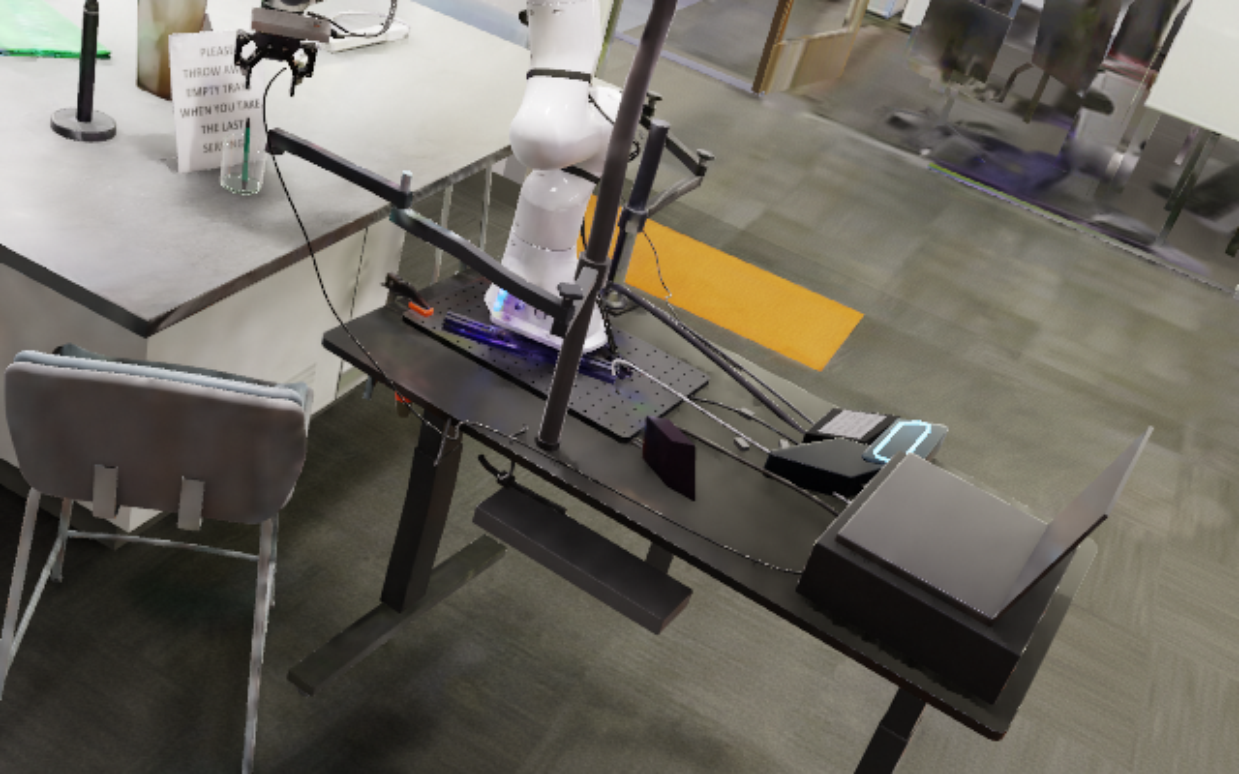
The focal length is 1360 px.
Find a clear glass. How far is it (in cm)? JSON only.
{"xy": [244, 180], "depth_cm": 255.7}
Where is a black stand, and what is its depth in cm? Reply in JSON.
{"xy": [66, 122], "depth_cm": 258.8}
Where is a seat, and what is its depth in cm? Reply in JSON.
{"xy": [237, 446], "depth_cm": 222.3}
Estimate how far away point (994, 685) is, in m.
1.829
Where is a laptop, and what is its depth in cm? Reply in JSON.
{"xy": [965, 573], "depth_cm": 189.3}
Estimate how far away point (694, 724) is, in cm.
310.8
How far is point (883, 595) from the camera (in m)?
1.868
